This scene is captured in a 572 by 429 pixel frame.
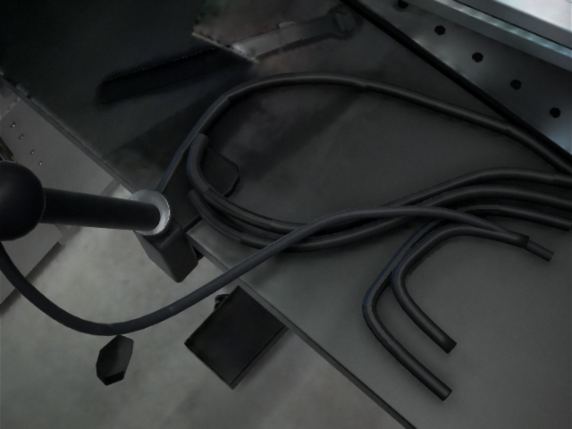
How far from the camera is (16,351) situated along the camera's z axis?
4.559ft

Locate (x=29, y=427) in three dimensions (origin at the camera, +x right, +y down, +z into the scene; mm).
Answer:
(-283, 235, 1360)

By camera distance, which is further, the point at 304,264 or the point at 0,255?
the point at 304,264

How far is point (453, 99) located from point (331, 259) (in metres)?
0.109

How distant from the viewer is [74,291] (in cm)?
140.9

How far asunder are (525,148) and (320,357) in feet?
2.473

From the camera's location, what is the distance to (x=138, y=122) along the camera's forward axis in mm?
661

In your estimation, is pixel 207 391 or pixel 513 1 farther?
pixel 207 391

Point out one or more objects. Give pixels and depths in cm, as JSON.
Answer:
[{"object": "thick cable", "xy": [301, 78], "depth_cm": 65.4}]

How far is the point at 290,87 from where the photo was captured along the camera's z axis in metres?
0.662

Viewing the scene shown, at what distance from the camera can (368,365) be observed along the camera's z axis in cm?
61.1

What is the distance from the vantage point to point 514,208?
0.623 meters

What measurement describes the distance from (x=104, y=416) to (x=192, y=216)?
77.3cm

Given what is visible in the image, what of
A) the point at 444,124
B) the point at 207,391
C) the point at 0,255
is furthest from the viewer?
the point at 207,391

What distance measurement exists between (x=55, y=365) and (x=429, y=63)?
2.742ft

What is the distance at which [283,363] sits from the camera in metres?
1.366

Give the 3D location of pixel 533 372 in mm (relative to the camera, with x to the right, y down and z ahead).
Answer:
(121, 77, 604)

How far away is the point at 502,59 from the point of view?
0.646m
